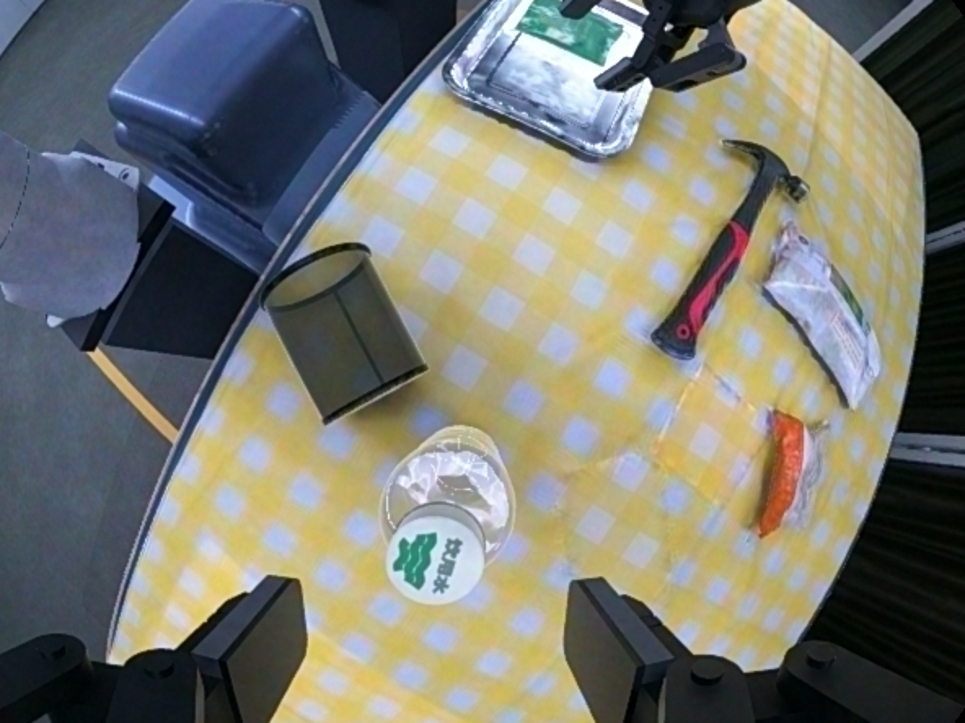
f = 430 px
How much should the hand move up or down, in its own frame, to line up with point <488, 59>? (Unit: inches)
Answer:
Up by 14.5 in.
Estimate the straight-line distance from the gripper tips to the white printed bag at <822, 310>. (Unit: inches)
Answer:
17.7 in.
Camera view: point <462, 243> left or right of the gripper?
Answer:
Right.
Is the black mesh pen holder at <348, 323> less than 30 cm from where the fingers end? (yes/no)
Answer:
Yes.
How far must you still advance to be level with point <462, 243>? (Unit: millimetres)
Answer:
248 mm.
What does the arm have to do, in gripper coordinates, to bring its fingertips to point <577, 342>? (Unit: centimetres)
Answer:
Right by 11.0 cm, up by 8.7 cm, forward by 24.7 cm.
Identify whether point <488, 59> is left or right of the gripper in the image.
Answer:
Right.
